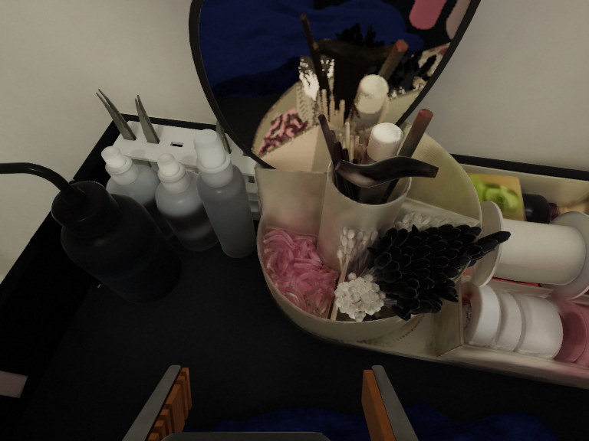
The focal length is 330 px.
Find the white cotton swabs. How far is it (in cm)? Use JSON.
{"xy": [353, 290], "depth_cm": 18.8}
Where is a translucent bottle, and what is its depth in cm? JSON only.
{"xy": [235, 233], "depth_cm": 26.9}
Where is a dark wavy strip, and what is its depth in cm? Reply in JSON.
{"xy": [391, 167], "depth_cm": 16.4}
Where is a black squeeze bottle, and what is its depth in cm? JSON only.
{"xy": [132, 266], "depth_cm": 23.1}
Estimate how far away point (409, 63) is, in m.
0.162
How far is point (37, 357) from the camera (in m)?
0.250
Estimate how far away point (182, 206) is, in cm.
25.4
